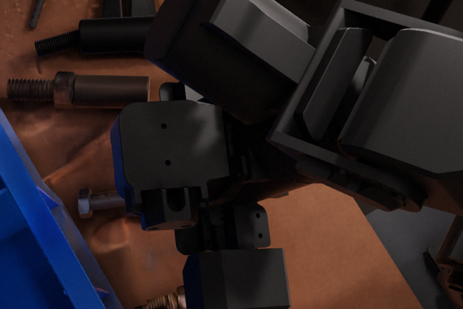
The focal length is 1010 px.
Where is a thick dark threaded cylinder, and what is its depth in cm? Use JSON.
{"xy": [113, 86], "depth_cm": 68.2}
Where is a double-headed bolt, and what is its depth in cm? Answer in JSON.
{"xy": [105, 200], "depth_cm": 67.9}
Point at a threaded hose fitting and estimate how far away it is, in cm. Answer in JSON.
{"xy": [162, 305], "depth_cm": 66.1}
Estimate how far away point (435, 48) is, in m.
0.427
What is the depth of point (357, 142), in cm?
43.0
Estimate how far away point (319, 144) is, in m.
0.489
